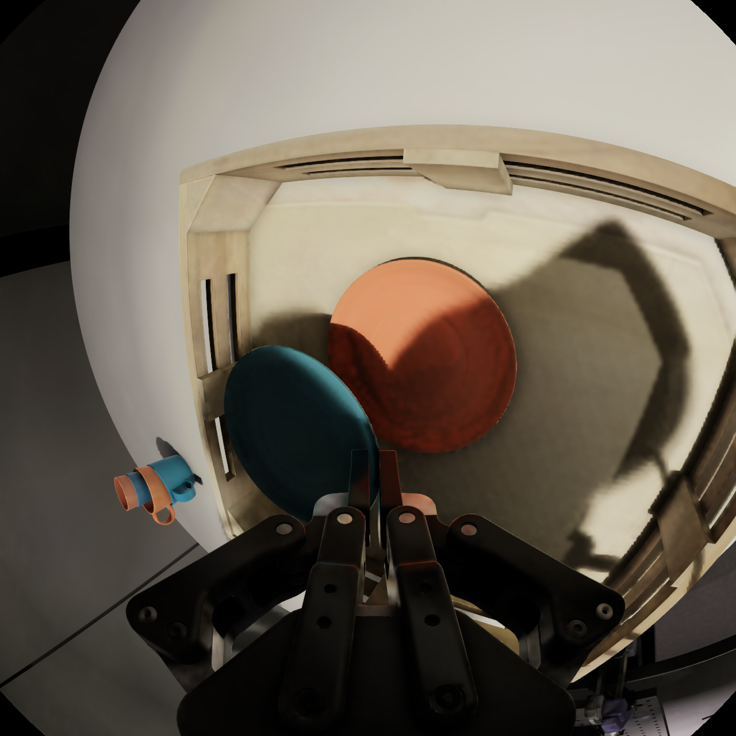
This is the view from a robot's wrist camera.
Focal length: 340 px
Query: Robot: what's my move to the blue cup near x=181, y=475 in my own frame, on all axes (meters)? Answer in a sentence.
Result: Your fingertips get to the blue cup near x=181, y=475 if you move the hand 0.222 metres to the left, 0.145 metres down and 0.163 metres forward.
Query: Robot: what's my move to the orange cup near x=164, y=495 in my own frame, on all axes (meters)? Answer in a sentence.
Result: Your fingertips get to the orange cup near x=164, y=495 if you move the hand 0.234 metres to the left, 0.152 metres down and 0.132 metres forward.
Query: Robot: what's my move to the small orange cup near x=126, y=497 in my own frame, on all axes (meters)? Answer in a sentence.
Result: Your fingertips get to the small orange cup near x=126, y=497 if you move the hand 0.265 metres to the left, 0.138 metres down and 0.103 metres forward.
Query: Robot: what's my move to the orange plate near x=453, y=357 in my own frame, on all axes (meters)? Answer in a sentence.
Result: Your fingertips get to the orange plate near x=453, y=357 if you move the hand 0.038 metres to the right, 0.041 metres up and 0.030 metres forward.
